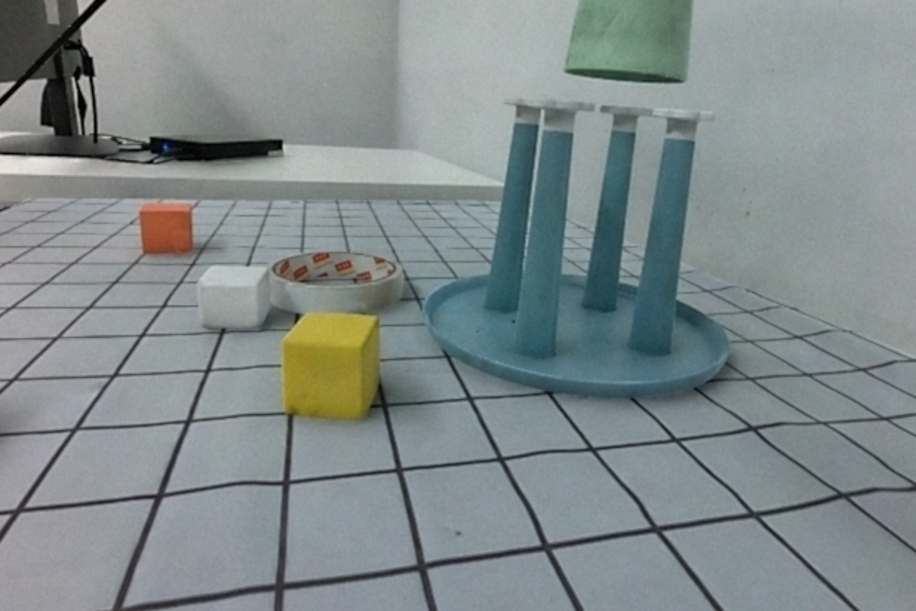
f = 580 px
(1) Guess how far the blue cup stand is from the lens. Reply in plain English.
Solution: 36.1cm.
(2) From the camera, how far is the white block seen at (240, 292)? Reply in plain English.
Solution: The white block seen at (240, 292) sits about 31.5cm away.
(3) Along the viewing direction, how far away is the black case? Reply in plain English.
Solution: I'd say 89.1cm.
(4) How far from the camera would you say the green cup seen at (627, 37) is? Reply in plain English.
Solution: About 31.4cm from the camera.
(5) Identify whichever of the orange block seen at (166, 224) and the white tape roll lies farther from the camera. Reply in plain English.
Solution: The orange block sits farther back.
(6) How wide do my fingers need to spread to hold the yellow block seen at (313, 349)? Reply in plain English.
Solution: Just about 4.2cm.
